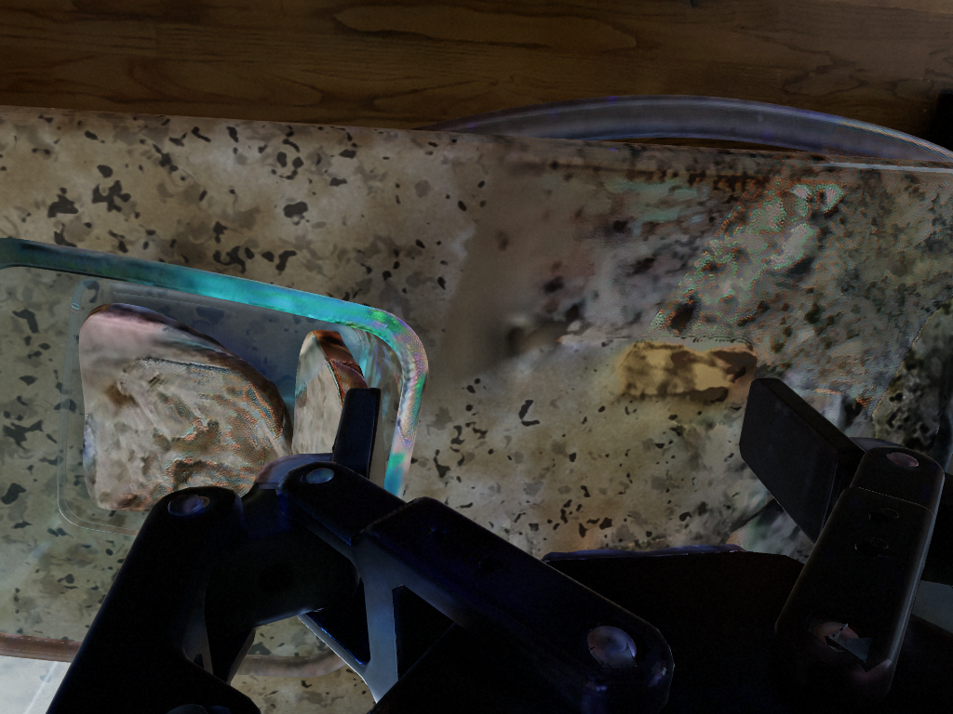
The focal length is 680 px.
- Horizontally speaking, is pixel (239, 360) right of the tool tip?
= No
- Is pixel (596, 122) within 39 mm of the gripper's line of approach?
= No
- Is the gap between the fingertips and pixel (183, 395) smaller than 100 mm?
= No
- How far ahead, along the approach direction, is pixel (239, 360) from the gripper fingers (mm)? Number only.
= 120
- What is the distance between the camera and pixel (596, 122) (mm)? Number only.
= 396
